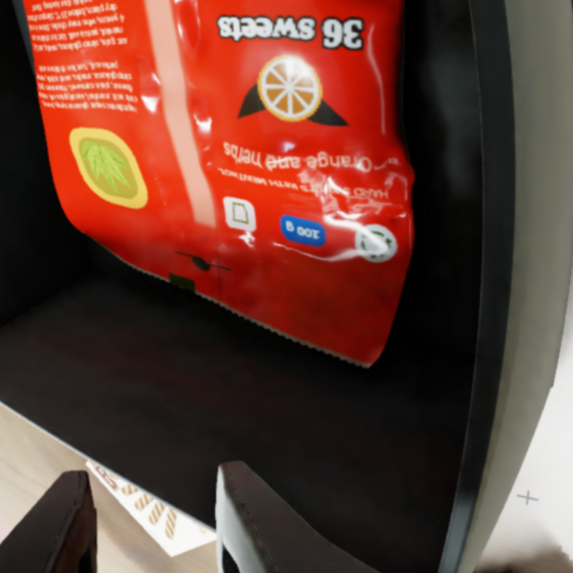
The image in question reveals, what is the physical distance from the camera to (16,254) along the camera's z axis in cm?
18.8

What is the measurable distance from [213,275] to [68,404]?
0.053m

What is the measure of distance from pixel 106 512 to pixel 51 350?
0.910 feet

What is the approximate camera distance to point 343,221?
11.9 centimetres

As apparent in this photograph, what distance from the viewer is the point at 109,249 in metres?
0.171

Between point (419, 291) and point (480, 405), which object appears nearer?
point (480, 405)

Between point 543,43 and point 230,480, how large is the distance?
0.074m

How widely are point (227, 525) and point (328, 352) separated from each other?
0.062 m

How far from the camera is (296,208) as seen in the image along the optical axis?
4.78 inches

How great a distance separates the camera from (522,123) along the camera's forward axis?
1.63 inches

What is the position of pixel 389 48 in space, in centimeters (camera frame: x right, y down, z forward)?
(2.0, -4.4, 9.6)

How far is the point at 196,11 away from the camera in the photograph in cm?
10.0

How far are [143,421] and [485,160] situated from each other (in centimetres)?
11.1

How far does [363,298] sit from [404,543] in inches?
2.18

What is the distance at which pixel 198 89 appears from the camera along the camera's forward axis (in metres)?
0.111

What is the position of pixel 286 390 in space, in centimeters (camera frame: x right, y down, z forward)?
(0.0, 2.5, 13.5)

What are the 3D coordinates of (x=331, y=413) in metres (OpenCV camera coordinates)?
(0.011, 0.029, 0.126)

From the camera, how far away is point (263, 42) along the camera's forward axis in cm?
9.8

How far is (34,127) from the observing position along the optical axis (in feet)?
0.610
